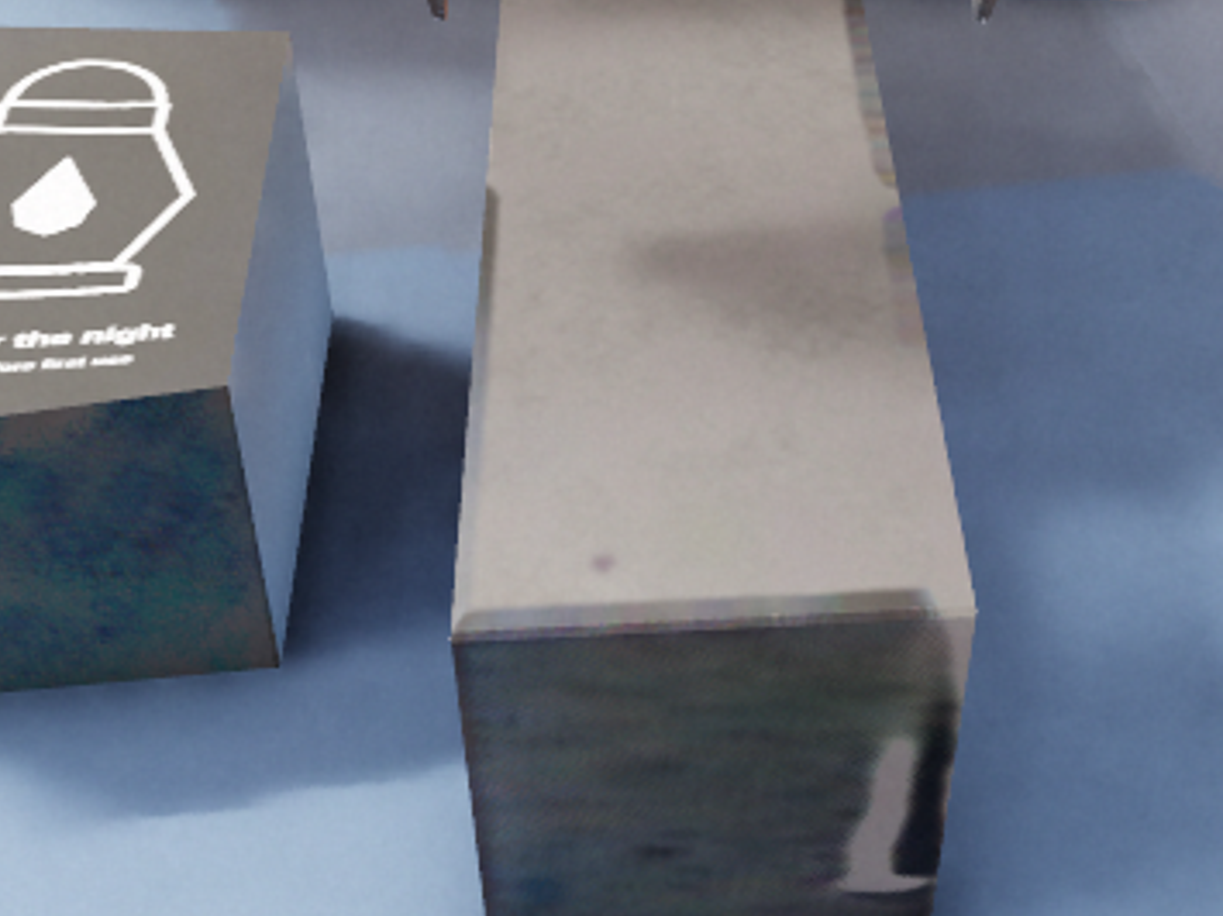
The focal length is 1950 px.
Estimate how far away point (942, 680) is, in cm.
29.2
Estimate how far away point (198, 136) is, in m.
0.39
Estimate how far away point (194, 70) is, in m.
0.40
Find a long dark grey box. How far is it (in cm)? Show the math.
Position in the image: (670, 535)
Endpoints: (465, 453), (943, 432)
Size in pixels = sqrt((943 - 465)^2 + (453 - 432)^2) = 478 px
Real size: about 7.5 cm
Distance from the camera = focal length * real size / size in pixels = 1950 * 7.5 / 478 = 30.6 cm
